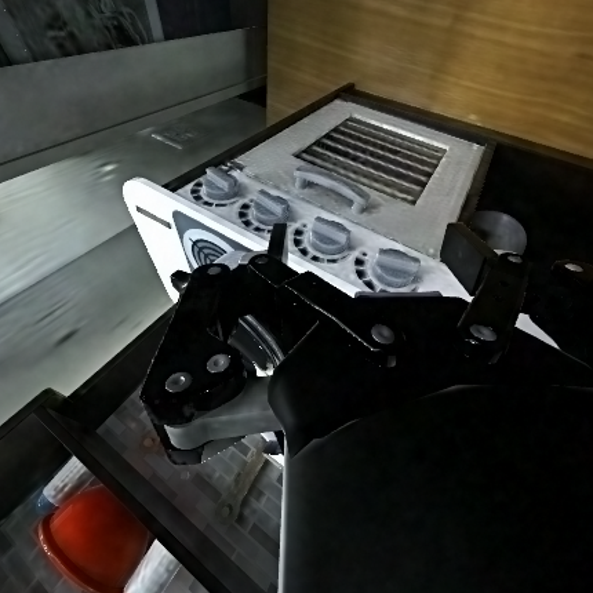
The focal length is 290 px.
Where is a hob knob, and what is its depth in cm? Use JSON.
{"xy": [393, 270], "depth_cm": 26.2}
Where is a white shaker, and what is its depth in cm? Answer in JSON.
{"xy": [160, 564], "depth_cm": 26.3}
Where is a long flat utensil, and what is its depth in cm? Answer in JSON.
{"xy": [240, 491], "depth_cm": 35.7}
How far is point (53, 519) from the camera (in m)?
0.272
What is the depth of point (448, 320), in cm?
8.4
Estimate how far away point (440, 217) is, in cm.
35.4
